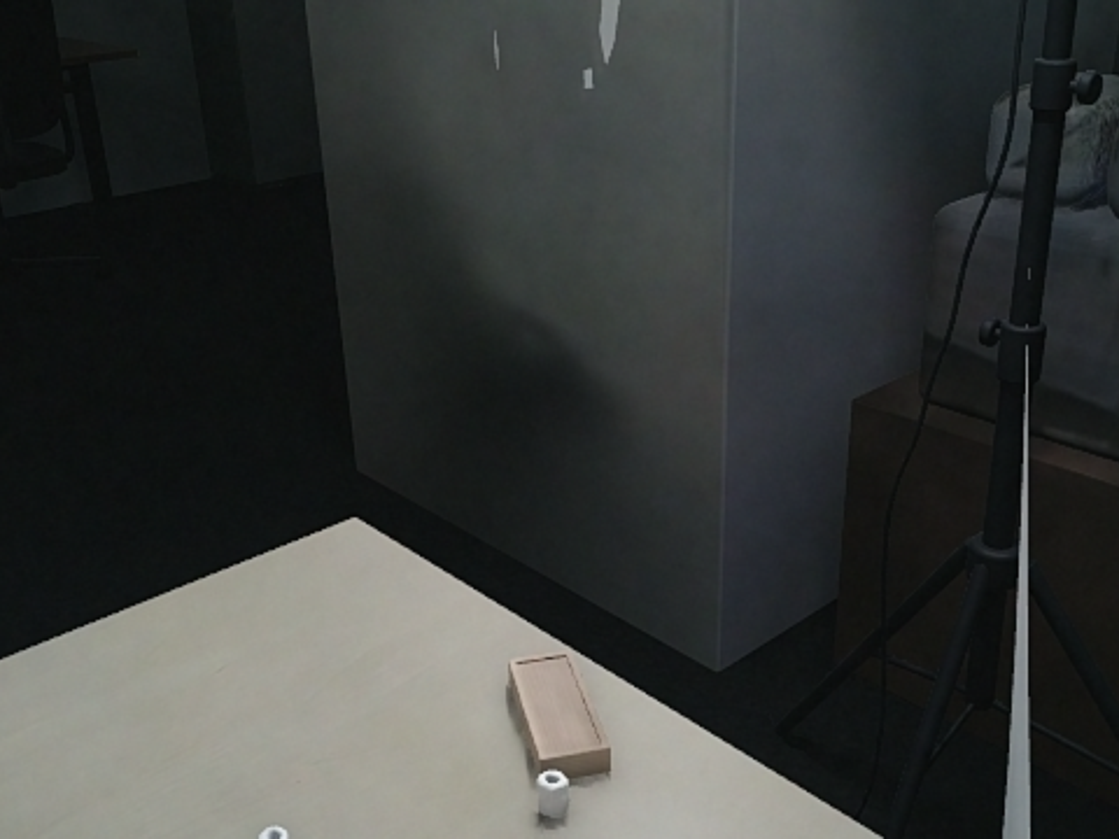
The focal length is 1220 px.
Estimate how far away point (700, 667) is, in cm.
213.3
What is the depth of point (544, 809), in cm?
74.1
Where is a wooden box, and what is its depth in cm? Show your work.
Pixel: (562, 725)
Endpoints: (523, 727), (594, 705)
Size in the image = √((594 - 523)² + (727 - 705)²) = 74 px
Real size ≈ 4.9 cm
Distance from the camera = focal length × real size / size in the image = 1220 × 4.9 / 74 = 80.8 cm
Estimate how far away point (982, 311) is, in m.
1.758
